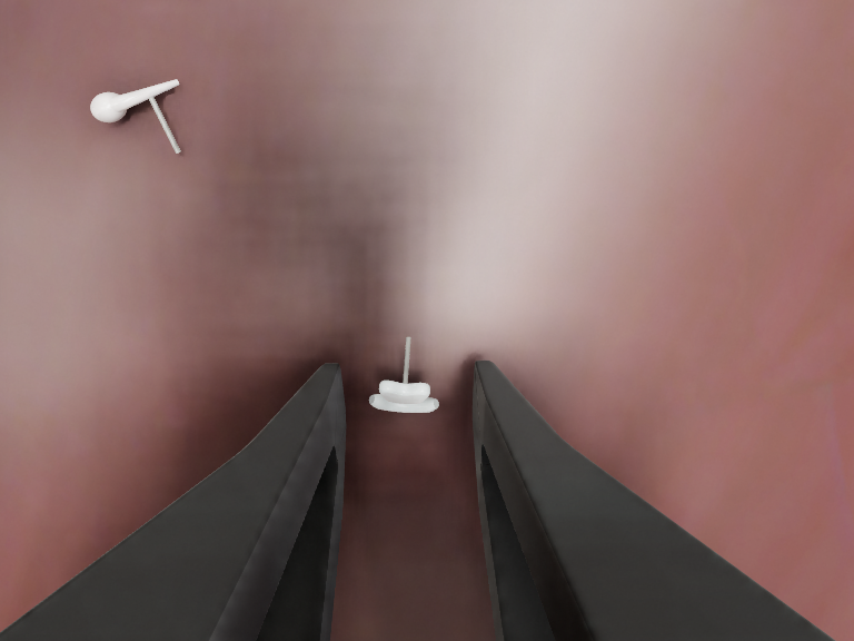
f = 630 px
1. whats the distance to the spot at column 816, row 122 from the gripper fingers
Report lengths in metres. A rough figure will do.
0.08 m
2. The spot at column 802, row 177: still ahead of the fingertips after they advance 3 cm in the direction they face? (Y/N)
N
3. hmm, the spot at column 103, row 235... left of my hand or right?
Left
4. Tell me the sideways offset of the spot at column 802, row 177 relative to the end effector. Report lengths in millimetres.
70 mm right
